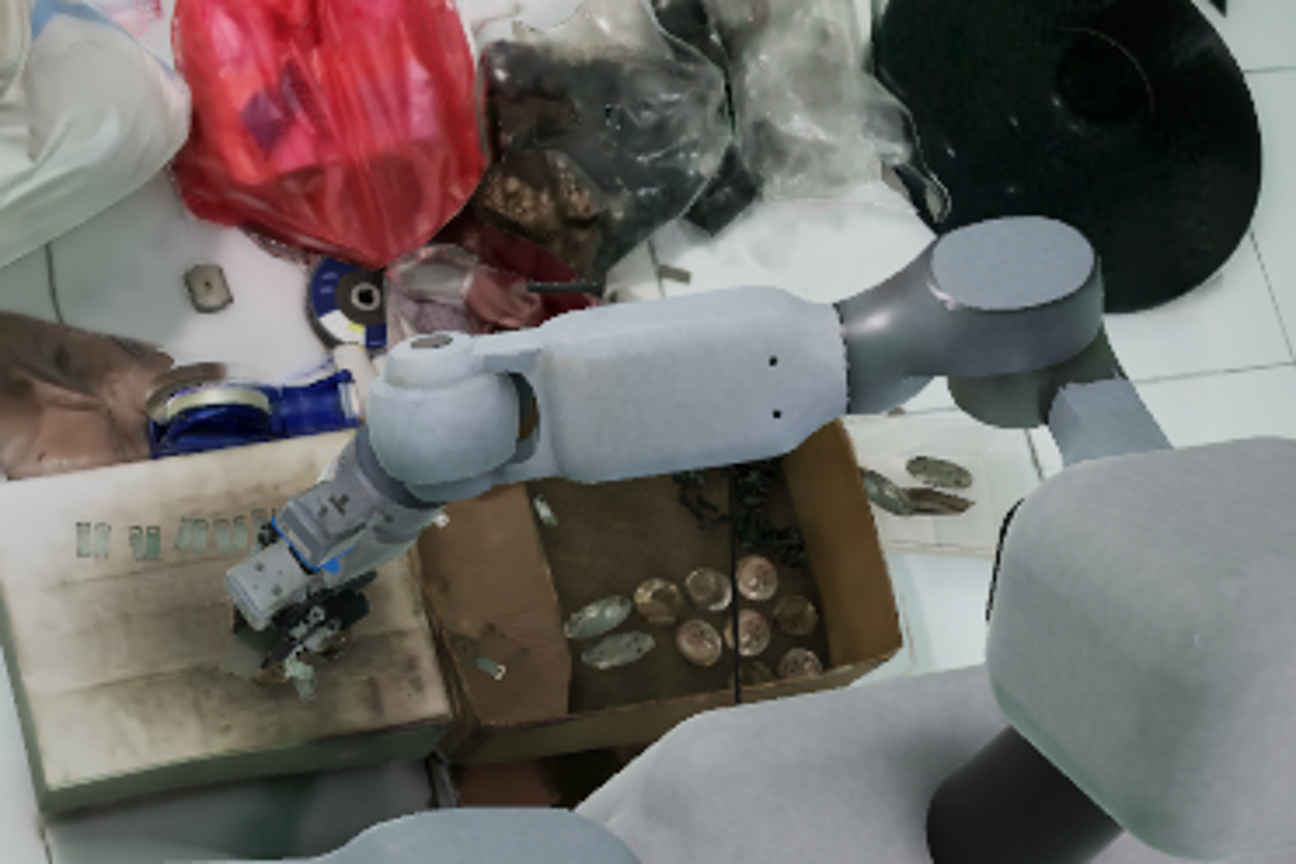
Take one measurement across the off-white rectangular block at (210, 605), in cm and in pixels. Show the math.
Actual size ≈ 25.7 cm
Edge pixels: (187, 456), (237, 776)
Size in the image = √((237 − 187)² + (776 − 456)²) = 324 px
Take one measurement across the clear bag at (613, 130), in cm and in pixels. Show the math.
Actual size ≈ 22.6 cm
Edge pixels: (578, 1), (644, 240)
Size in the image = √((644 − 578)² + (240 − 1)²) = 248 px
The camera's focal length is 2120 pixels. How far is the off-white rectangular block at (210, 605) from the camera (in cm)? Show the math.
Distance = focal length × actual size ÷ size in the image = 2120 × 25.7 ÷ 324 = 168.2 cm
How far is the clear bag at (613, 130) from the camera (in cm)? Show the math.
Distance = focal length × actual size ÷ size in the image = 2120 × 22.6 ÷ 248 = 193.2 cm
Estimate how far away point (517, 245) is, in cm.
188.9
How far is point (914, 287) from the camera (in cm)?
126.2
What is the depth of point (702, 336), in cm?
126.9
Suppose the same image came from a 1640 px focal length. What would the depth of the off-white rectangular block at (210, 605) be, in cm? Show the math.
Distance = focal length × actual size ÷ size in the image = 1640 × 25.7 ÷ 324 = 130.1 cm
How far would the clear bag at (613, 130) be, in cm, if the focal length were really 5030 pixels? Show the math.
Distance = focal length × actual size ÷ size in the image = 5030 × 22.6 ÷ 248 = 458.4 cm
